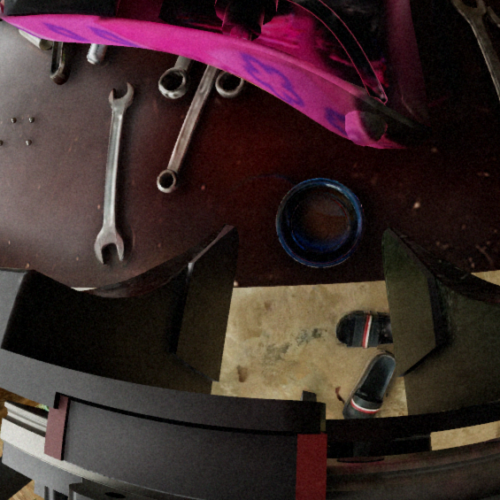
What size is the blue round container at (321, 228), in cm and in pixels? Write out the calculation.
Real size: about 4.3 cm
Opposite edges: (320, 177), (320, 267)
Size in pixels = 267 - 177 = 90 px
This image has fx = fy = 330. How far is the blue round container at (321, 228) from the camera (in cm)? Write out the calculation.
Depth = focal length * real size / size in pixels = 330 * 4.3 / 90 = 15.8 cm
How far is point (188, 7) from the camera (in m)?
0.122
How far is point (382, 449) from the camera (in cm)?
6.4
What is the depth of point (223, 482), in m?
0.024
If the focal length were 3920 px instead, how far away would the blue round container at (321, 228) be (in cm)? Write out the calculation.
Depth = focal length * real size / size in pixels = 3920 * 4.3 / 90 = 187.3 cm
